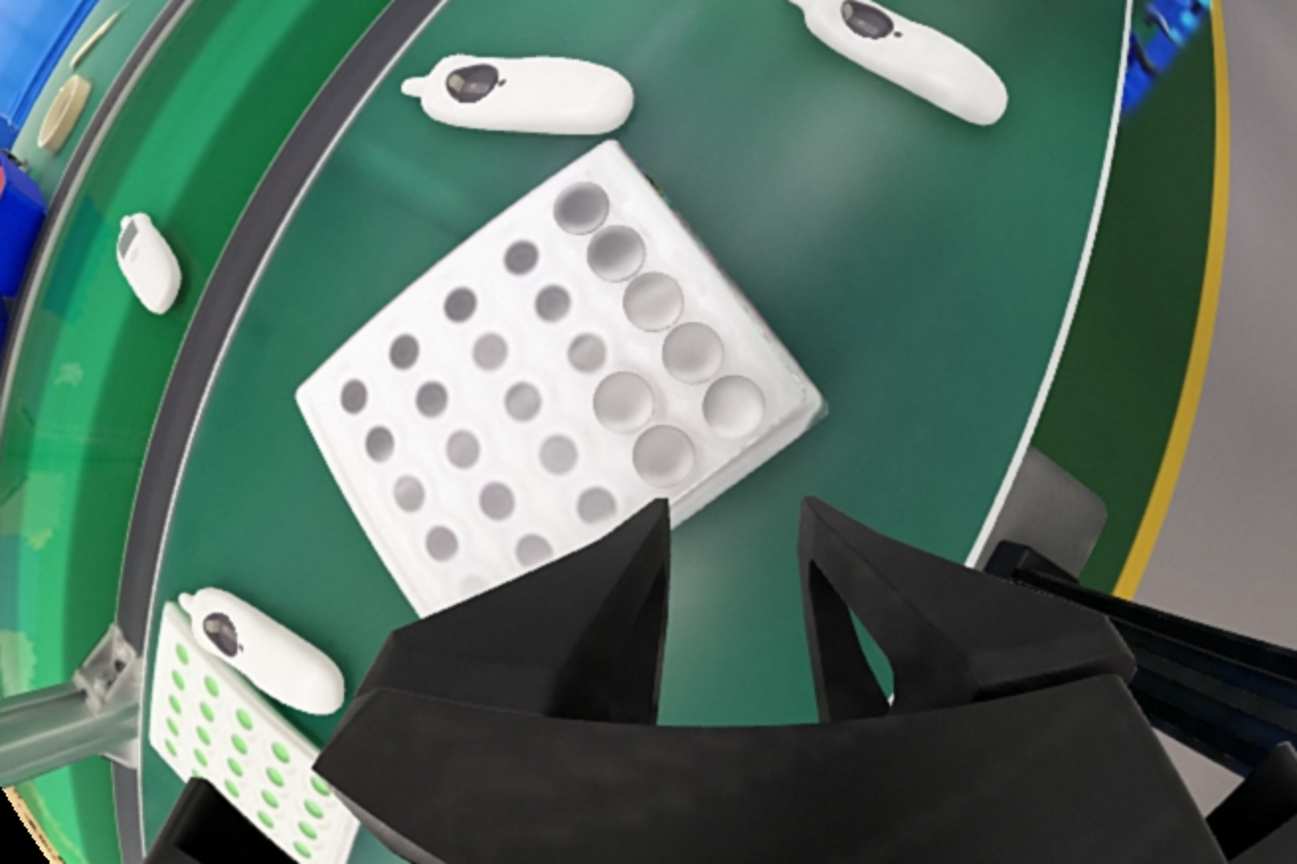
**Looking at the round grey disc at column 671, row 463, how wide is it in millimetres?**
20

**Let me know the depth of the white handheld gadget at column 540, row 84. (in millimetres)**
204

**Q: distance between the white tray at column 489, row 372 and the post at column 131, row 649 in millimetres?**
333

